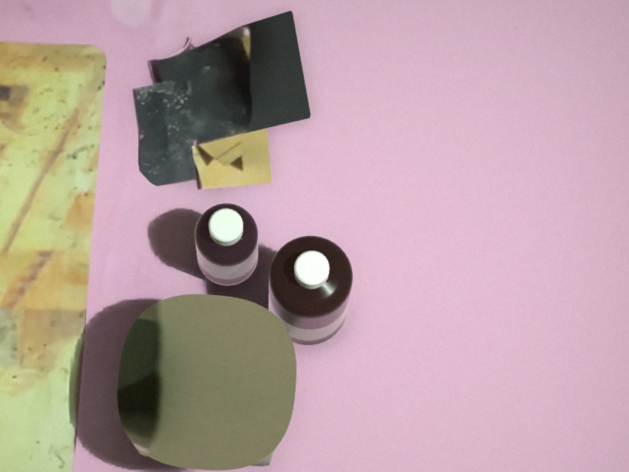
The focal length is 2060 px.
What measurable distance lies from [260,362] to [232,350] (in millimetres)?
17

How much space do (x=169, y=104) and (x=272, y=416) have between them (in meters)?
0.215

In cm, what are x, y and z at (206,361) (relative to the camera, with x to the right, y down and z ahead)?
(-5.9, 6.9, 112.8)

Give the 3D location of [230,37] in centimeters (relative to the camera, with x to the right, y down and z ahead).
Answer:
(-5.0, -11.9, 123.8)

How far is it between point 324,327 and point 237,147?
13.2 cm

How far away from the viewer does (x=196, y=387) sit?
1124 millimetres

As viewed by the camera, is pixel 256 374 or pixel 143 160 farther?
pixel 143 160

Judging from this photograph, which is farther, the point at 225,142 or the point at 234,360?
the point at 225,142

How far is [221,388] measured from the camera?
1.125 meters

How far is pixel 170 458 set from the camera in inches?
43.87

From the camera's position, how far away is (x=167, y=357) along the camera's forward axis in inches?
44.41

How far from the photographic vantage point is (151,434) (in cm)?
111.7

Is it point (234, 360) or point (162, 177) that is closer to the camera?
point (234, 360)

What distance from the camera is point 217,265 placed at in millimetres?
1154

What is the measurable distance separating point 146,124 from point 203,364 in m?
0.172

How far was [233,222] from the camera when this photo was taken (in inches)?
44.64

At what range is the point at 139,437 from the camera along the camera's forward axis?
111.7cm
